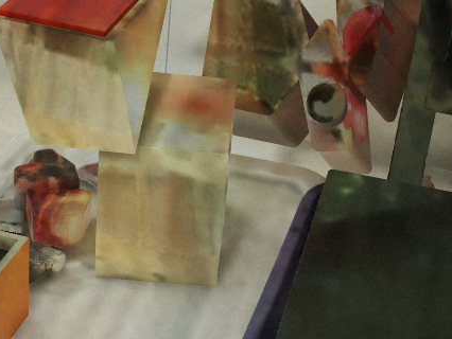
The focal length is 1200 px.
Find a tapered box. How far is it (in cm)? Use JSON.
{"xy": [69, 45], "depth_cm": 84.3}
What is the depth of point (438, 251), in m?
0.923
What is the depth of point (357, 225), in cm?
94.6
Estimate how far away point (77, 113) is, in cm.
85.7
